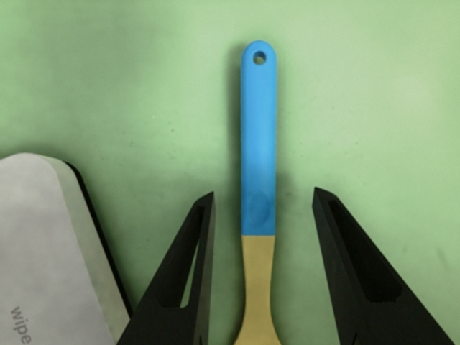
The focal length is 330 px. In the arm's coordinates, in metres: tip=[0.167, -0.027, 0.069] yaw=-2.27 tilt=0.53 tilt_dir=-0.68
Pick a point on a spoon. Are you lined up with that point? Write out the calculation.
Spoon: at (263, 98)
Going straight down, the gripper lands at: (261, 197)
Gap right in the image: about 0.002 m
Gap up in the image: about 0.038 m
Image right, in the arm's axes = (cos(yaw), sin(yaw)) = (cos(-2.27), sin(-2.27)) = (-0.644, -0.765)
Image up, in the arm's axes = (-sin(yaw), cos(yaw)) = (0.765, -0.644)
Move = gap right * image right + gap up * image up = 0.002 * (-0.644, -0.765) + 0.038 * (0.765, -0.644) = (0.028, -0.026) m
New position = tip + move = (0.167, -0.027) + (0.028, -0.026) = (0.195, -0.053) m
Distance to move = sqrt(0.028^2 + (-0.026)^2) = 0.038 m
Lined up (within 0.02 m)? 0.038 >= 0.02, so no
